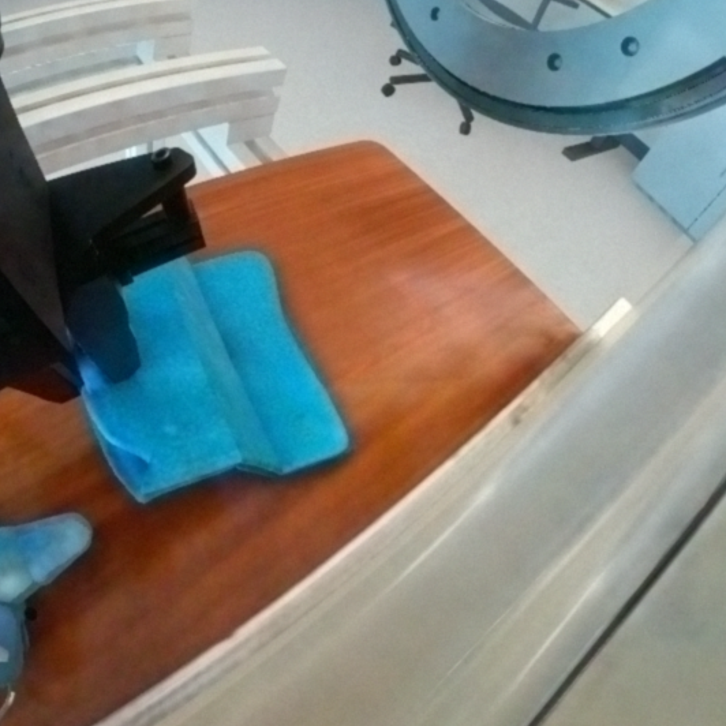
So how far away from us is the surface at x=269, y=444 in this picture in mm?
179 mm
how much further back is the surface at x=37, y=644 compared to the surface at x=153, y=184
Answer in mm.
28 mm
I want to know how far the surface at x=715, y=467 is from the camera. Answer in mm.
86 mm
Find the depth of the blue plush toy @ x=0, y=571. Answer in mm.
104 mm
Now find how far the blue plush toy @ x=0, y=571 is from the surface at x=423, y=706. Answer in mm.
115 mm
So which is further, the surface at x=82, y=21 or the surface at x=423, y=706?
the surface at x=82, y=21
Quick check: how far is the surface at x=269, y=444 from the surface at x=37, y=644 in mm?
118 mm
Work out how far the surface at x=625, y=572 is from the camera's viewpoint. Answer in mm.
83 mm
